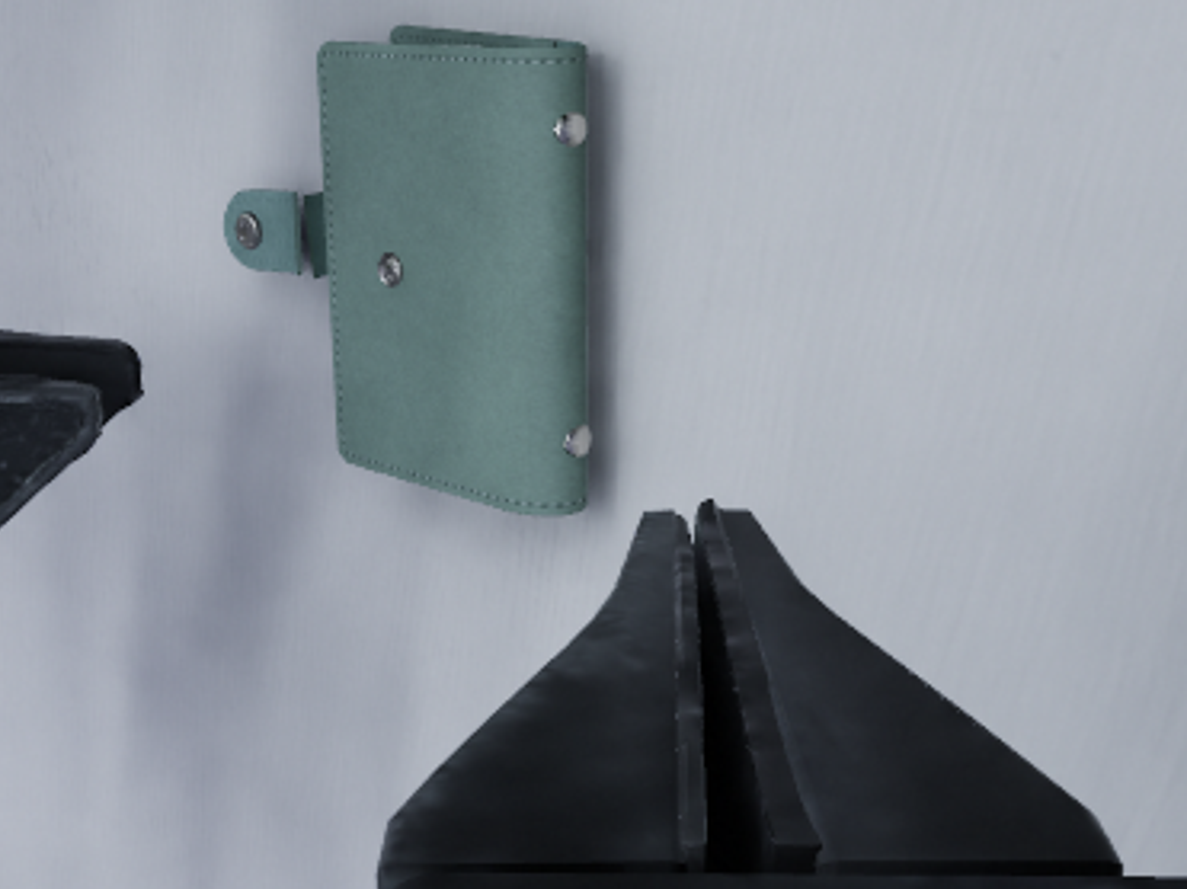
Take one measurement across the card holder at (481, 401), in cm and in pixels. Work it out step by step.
Actual span ≈ 11.0 cm
Edge pixels: (445, 29), (449, 492)
Apparent span = sqrt((449 - 445)^2 + (492 - 29)^2) = 463 px
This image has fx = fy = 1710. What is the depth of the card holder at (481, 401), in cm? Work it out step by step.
Distance = focal length * actual span / apparent span = 1710 * 11.0 / 463 = 40.6 cm
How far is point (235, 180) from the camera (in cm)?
48.7
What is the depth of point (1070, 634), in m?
0.321
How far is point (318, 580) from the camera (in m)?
0.499
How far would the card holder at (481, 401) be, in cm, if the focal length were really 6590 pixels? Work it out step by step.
Distance = focal length * actual span / apparent span = 6590 * 11.0 / 463 = 156.6 cm
